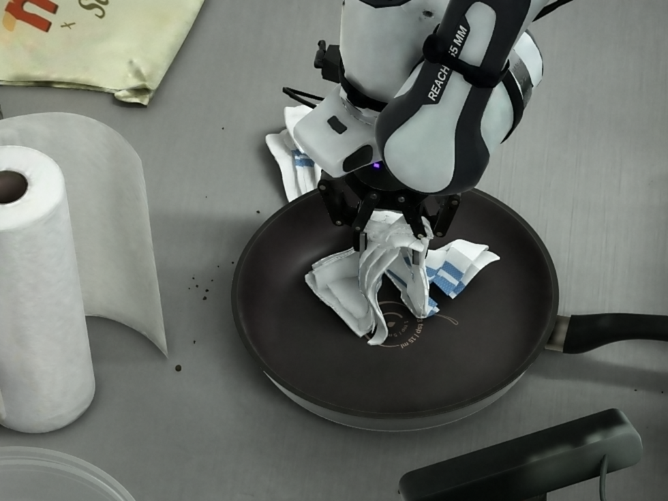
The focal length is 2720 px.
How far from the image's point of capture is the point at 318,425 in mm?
2555

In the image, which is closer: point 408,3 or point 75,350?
point 408,3

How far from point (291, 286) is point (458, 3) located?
1.865ft

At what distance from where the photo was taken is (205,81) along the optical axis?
9.423ft

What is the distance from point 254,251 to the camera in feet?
8.655

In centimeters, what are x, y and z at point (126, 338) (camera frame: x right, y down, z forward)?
(-20.1, 8.5, 263.5)

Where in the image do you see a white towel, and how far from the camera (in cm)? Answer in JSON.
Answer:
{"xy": [356, 299], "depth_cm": 262.7}

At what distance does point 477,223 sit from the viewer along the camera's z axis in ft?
8.815

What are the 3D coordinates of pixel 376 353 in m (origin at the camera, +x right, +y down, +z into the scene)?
(0.041, 0.099, 2.607)

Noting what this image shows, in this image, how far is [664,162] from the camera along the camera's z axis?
277.1 cm

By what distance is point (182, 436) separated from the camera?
8.368ft

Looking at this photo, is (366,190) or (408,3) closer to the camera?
(408,3)

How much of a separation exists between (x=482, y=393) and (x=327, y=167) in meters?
0.270

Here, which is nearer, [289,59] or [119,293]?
[119,293]

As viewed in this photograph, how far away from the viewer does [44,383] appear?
250.7cm

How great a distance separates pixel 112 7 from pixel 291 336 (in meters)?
0.513

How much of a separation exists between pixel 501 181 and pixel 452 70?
56.6 centimetres

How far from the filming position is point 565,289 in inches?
104.72
